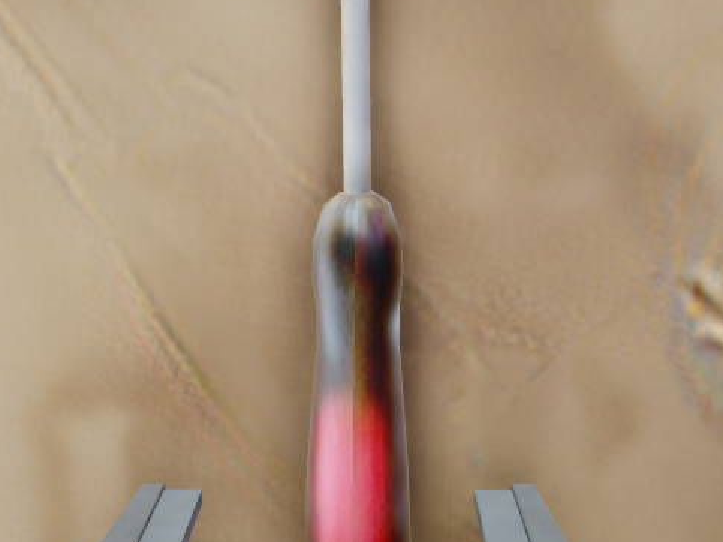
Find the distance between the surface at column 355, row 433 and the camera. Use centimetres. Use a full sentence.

The distance from the camera to the surface at column 355, row 433 is 17.6 centimetres.

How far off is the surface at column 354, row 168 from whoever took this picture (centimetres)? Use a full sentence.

The surface at column 354, row 168 sits 17.9 centimetres from the camera.

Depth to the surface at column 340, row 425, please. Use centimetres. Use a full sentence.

From the lens, the surface at column 340, row 425 is about 17.6 centimetres away.

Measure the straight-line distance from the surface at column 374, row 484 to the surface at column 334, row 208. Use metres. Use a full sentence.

Going straight from the surface at column 374, row 484 to the surface at column 334, row 208 covers 0.052 metres.

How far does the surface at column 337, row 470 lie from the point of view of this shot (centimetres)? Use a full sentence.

The distance from the camera to the surface at column 337, row 470 is 17.6 centimetres.

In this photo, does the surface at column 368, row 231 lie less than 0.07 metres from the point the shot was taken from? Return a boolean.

False

